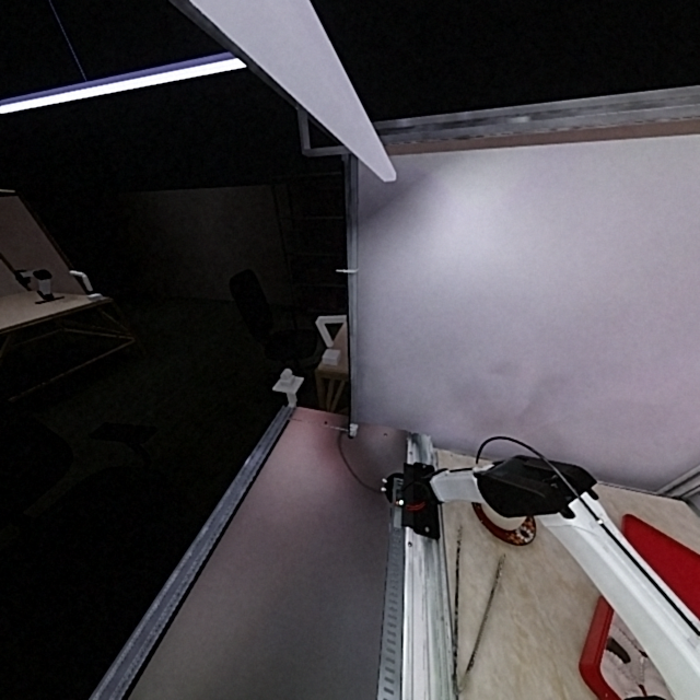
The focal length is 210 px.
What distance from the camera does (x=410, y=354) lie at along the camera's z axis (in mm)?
659

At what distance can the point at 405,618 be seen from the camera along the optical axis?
0.463 m

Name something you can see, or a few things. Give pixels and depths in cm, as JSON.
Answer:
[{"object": "white paper cup", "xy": [632, 671], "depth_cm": 39.9}, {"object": "red box", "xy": [587, 661], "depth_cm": 39.8}, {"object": "dark red patterned saucer", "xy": [511, 536], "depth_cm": 56.5}]

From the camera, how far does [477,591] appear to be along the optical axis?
494mm

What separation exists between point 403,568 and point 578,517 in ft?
1.489

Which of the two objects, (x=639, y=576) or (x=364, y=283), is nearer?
(x=639, y=576)

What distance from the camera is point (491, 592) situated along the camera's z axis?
0.487m

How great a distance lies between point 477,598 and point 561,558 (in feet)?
0.835

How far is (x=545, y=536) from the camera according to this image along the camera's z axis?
57.4cm

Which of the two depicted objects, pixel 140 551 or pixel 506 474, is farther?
pixel 140 551

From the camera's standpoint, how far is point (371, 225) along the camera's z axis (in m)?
0.498

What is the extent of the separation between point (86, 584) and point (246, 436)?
3.320 feet

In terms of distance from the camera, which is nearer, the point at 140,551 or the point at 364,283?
the point at 364,283

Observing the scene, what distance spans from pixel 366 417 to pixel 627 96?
915 mm

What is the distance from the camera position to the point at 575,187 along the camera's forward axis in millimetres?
388

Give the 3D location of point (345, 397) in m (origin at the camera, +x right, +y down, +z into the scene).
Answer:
(-0.048, 0.461, 2.051)

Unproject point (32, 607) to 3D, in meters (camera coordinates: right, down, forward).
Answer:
(-0.995, 0.807, 0.663)

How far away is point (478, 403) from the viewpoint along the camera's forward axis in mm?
696
